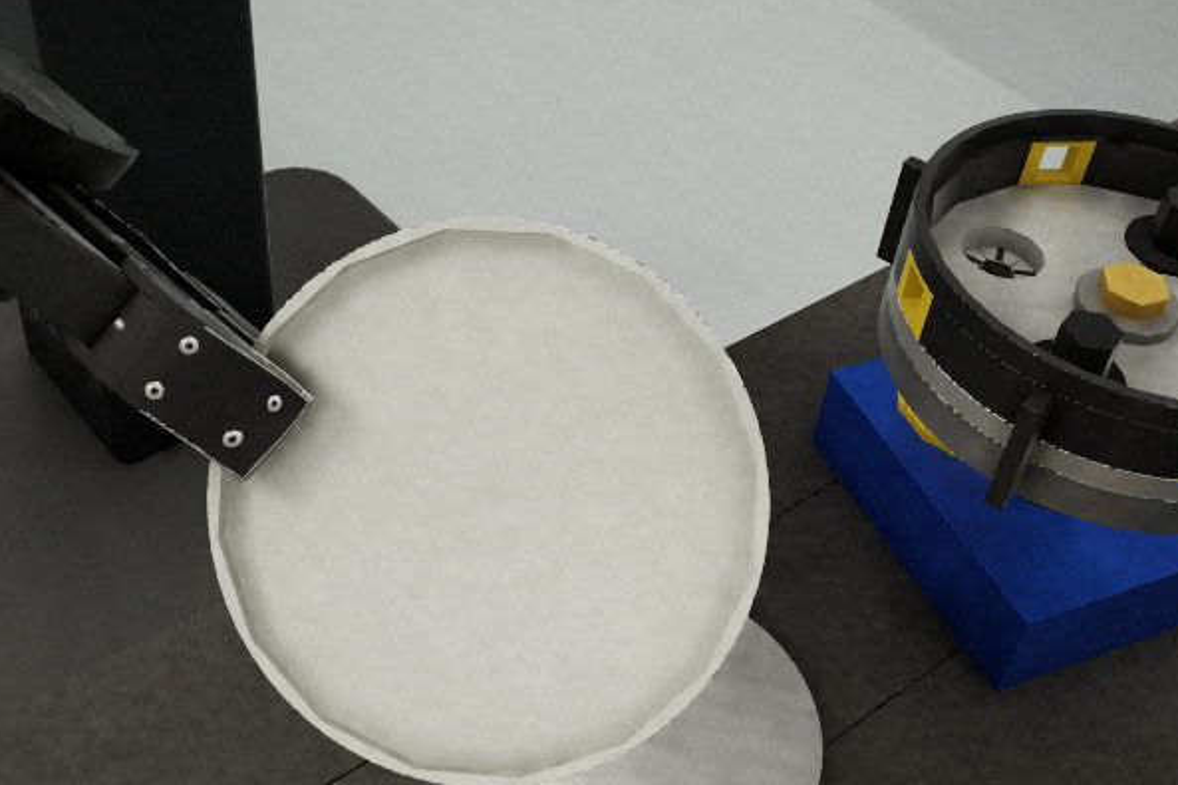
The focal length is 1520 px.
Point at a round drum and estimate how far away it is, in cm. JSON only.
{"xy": [1093, 517], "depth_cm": 45.9}
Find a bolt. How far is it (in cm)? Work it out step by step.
Position in the image: (1171, 239)
Edges: (1173, 187), (1173, 275)
Size in the image = 275 - 187 = 88 px
Physical size ≈ 3.0 cm
Distance = focal length × physical size / size in the image = 1520 × 3.0 / 88 = 51.8 cm
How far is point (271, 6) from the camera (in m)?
2.122
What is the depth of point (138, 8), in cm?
96.4
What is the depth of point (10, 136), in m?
0.360
